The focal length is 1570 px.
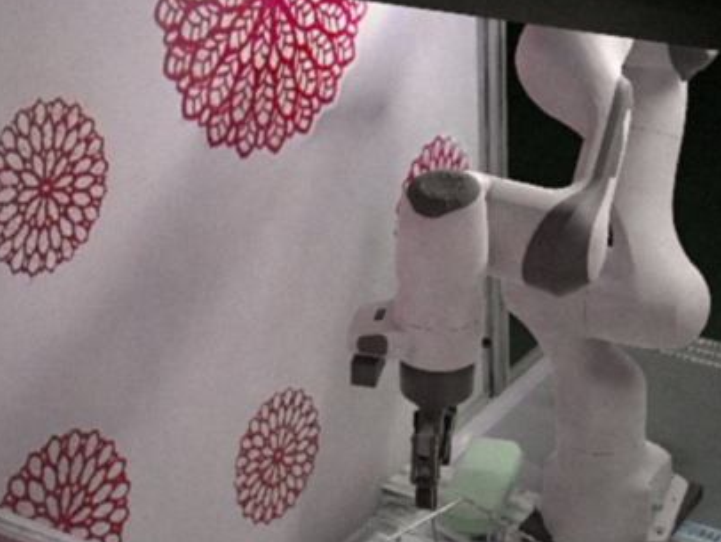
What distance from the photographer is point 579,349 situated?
187.1 cm

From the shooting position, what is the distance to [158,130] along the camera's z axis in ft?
5.305

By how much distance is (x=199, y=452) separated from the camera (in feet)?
5.888

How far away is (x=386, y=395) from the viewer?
211.9 cm

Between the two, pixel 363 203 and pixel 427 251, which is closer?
pixel 427 251

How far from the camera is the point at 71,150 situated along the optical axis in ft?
4.972

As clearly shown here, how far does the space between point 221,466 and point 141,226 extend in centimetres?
35.0

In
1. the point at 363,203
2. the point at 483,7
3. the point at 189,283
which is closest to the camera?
the point at 483,7

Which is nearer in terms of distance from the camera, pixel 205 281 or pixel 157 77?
pixel 157 77

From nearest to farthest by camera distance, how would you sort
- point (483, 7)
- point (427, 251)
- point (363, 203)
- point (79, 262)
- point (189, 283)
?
point (483, 7) < point (427, 251) < point (79, 262) < point (189, 283) < point (363, 203)

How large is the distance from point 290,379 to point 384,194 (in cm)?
27.3

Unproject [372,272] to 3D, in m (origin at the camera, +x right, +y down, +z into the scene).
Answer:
(0.015, 0.002, 2.023)

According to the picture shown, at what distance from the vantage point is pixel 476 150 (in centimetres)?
220.0

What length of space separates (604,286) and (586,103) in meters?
0.305

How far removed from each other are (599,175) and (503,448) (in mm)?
696

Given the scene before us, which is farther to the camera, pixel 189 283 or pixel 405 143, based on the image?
pixel 405 143

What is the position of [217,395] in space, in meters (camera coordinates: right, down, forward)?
(-0.164, 0.142, 1.800)

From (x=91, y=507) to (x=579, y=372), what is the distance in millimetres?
601

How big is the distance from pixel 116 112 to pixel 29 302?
0.677ft

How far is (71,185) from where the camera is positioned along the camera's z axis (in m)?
1.526

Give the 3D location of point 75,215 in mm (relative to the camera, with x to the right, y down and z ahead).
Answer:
(-277, -53, 1539)

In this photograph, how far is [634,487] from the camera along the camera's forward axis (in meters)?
1.926

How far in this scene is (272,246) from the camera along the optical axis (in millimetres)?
1828
